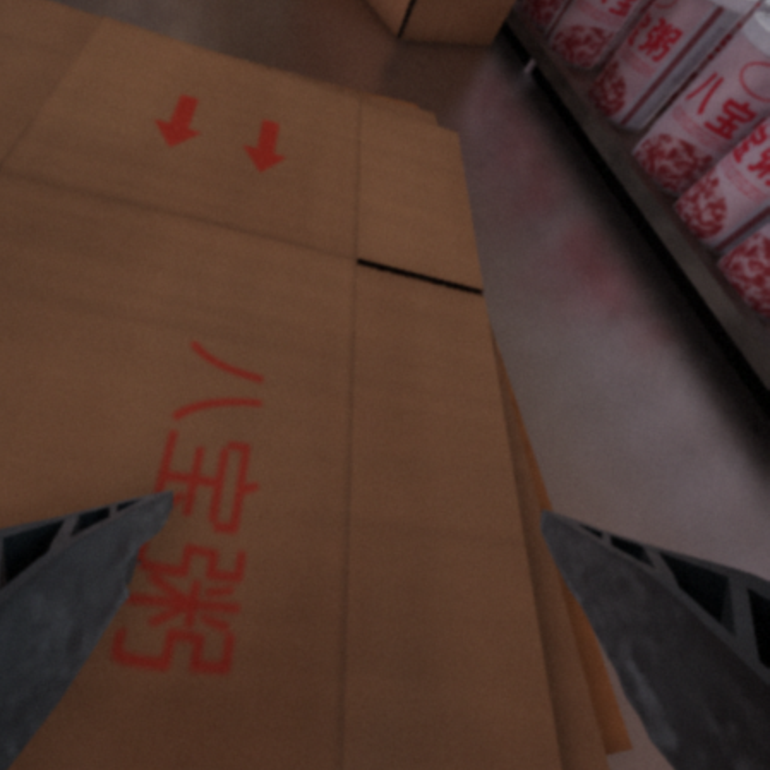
The approach depth from the fingertips to pixel [294, 194] is about one hundred twenty-eight millimetres.
Using the gripper's own axes, the move from the fingertips to pixel [222, 107] is sixty-seven millimetres to the left, one hundred twenty-eight millimetres up and one hundred fifty-three millimetres forward.
In the left-right direction, pixel [294, 194] is displaced from the claw by twenty-nine millimetres to the left.
Pixel [409, 453] lies roughly sixty-three millimetres from the fingertips.
In end-effector coordinates, the vertical delta from the gripper's pointing axis to pixel [294, 194] is eighty-three millimetres up.
